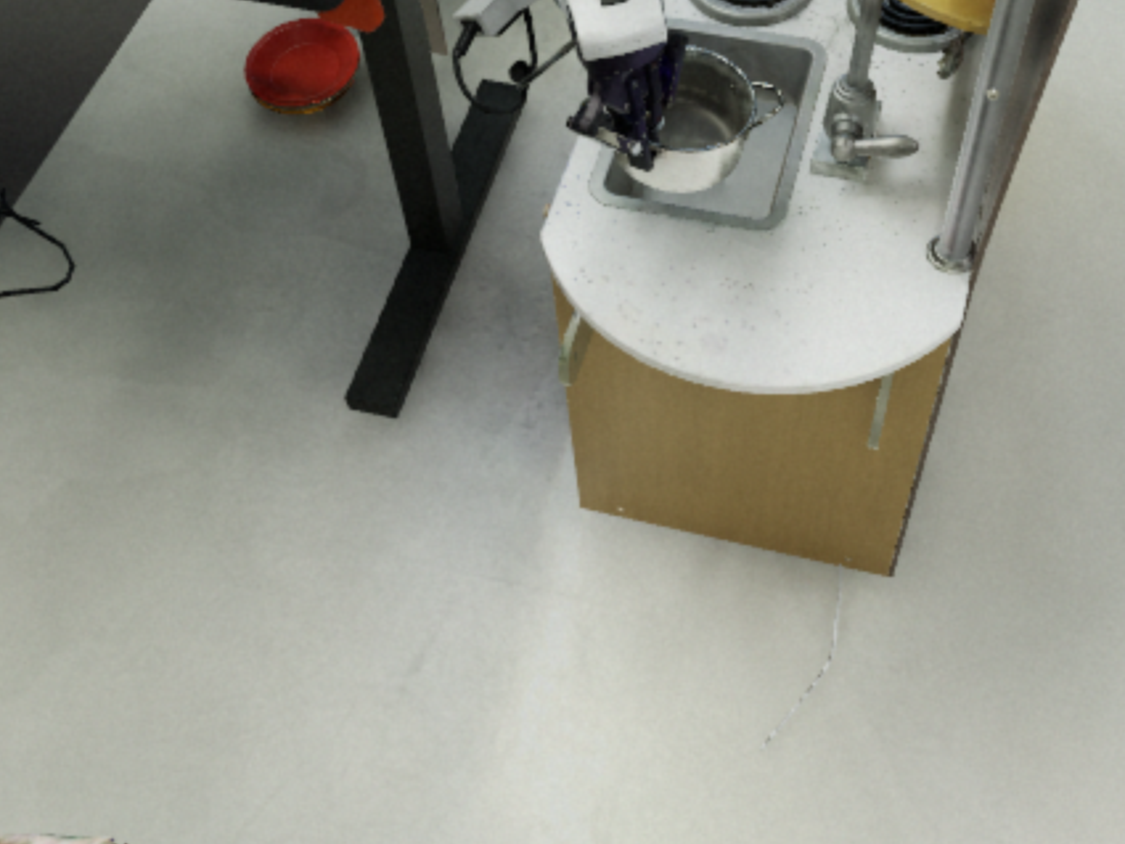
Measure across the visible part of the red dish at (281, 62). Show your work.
Physical size ≈ 17.2 cm
Opposite edges: (246, 62), (356, 62)
Apparent size = 356 - 246 = 110 px
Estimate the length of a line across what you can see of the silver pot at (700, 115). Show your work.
Physical size ≈ 13.0 cm
Opposite edges: (658, 187), (740, 69)
Apparent size = √((740 - 658)² + (187 - 69)²) = 144 px
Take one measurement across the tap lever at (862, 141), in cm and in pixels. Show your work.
Physical size ≈ 7.5 cm
Opposite edges: (831, 141), (917, 141)
Apparent size = 917 - 831 = 86 px
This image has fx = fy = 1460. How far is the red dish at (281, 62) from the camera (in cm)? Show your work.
Depth = focal length × physical size / apparent size = 1460 × 17.2 / 110 = 228.3 cm
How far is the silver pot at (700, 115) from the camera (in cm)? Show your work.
Depth = focal length × physical size / apparent size = 1460 × 13.0 / 144 = 131.8 cm
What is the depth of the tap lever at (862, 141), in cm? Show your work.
Depth = focal length × physical size / apparent size = 1460 × 7.5 / 86 = 127.3 cm
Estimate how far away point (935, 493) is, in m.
1.82
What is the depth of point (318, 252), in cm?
206.4
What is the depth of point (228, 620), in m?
1.77
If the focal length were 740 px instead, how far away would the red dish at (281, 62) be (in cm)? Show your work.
Depth = focal length × physical size / apparent size = 740 × 17.2 / 110 = 115.7 cm
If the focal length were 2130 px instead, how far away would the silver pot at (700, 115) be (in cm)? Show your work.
Depth = focal length × physical size / apparent size = 2130 × 13.0 / 144 = 192.3 cm
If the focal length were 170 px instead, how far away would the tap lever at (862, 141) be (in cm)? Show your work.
Depth = focal length × physical size / apparent size = 170 × 7.5 / 86 = 14.8 cm
